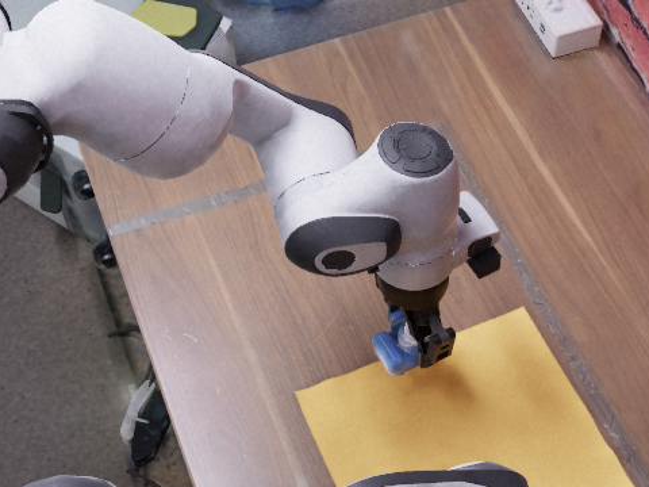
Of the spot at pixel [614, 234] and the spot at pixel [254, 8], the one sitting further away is the spot at pixel [254, 8].
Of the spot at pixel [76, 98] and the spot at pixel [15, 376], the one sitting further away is the spot at pixel [15, 376].
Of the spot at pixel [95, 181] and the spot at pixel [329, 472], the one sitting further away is the spot at pixel [95, 181].
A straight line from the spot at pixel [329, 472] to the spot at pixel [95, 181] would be 53 centimeters long.
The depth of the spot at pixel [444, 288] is 134 centimeters.
